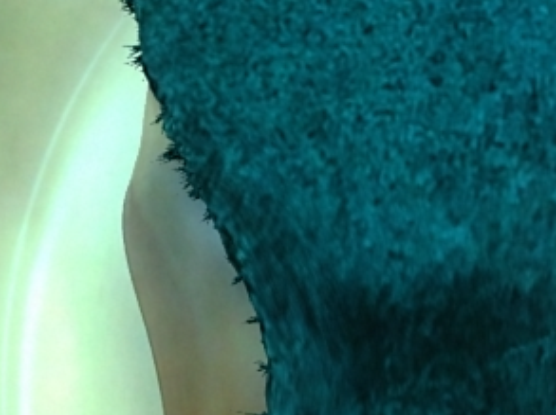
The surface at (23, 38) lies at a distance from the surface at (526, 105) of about 7.4 centimeters.
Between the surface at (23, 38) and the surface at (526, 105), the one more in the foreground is the surface at (526, 105).
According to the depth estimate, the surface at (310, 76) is 9.0 centimeters from the camera.
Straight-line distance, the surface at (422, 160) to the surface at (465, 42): 1.0 centimeters.
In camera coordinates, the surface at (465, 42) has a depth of 8.7 centimeters.
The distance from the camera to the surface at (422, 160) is 8.8 centimeters.
